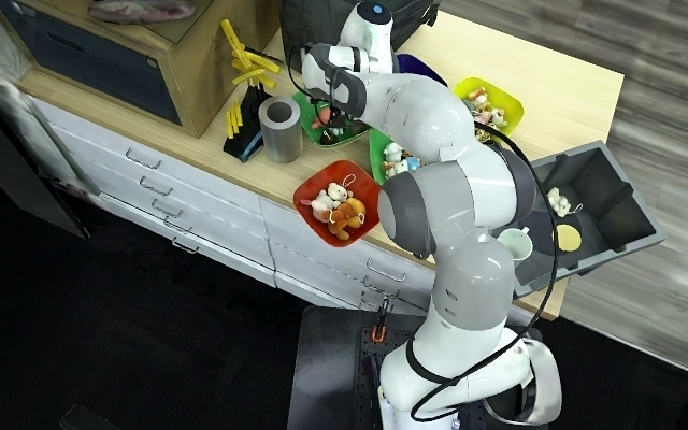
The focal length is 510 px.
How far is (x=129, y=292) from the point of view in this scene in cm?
209.0

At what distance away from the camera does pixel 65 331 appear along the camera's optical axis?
2.013 metres

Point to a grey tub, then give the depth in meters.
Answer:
[618, 228], 1.222 meters

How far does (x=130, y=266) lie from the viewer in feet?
7.021

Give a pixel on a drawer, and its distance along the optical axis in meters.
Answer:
(248, 241), 1.700 meters

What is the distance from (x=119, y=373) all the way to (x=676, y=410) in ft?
6.991

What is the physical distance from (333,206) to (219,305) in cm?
100.2

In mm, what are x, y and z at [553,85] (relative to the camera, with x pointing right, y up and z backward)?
(615, 381, -1508)

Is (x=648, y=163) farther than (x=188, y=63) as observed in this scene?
Yes

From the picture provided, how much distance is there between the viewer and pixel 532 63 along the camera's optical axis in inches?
60.72

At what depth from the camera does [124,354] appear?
1.983 metres

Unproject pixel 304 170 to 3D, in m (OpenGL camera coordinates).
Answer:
(-0.103, 0.118, -1.352)

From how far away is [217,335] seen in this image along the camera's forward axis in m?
2.026

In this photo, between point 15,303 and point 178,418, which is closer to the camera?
point 178,418

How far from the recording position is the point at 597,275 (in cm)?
219.4

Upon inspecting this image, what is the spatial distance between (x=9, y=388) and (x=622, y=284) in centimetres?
247.5

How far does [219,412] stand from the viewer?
1904 millimetres

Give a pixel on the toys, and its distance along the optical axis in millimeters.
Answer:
(332,190), 1277 millimeters

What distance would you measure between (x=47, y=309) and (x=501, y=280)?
198.9 centimetres

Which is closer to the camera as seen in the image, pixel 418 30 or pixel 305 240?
pixel 305 240
